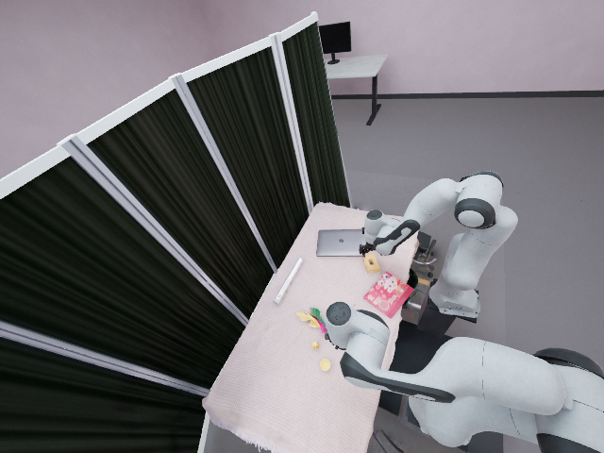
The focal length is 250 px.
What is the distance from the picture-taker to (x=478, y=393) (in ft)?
1.562

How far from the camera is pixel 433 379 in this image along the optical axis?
51.0cm

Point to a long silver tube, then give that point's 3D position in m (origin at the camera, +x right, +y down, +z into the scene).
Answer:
(283,290), at (-0.107, 0.370, 1.425)

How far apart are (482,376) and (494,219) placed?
470 mm

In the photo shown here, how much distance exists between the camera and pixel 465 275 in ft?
3.001

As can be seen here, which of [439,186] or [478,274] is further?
[478,274]

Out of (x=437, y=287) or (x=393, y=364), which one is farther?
(x=393, y=364)

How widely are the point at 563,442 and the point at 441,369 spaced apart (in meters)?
0.194

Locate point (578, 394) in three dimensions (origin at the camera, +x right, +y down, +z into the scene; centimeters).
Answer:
(49.6, 30.2, 43.9)

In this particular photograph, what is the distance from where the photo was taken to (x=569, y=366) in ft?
1.530

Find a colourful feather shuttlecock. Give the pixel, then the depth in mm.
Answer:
[315, 323], 1278 mm

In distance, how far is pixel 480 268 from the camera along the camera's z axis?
0.904m

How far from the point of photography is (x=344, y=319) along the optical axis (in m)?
0.645

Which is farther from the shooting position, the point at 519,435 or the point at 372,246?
the point at 372,246

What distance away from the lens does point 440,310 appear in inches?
47.38

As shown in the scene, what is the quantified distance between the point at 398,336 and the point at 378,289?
1.937ft

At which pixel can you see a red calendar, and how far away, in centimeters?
[394, 295], 130.0 centimeters

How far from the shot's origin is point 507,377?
0.446m

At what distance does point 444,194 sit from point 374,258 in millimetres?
706

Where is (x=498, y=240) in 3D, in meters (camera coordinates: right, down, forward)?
(0.642, 0.045, 0.799)
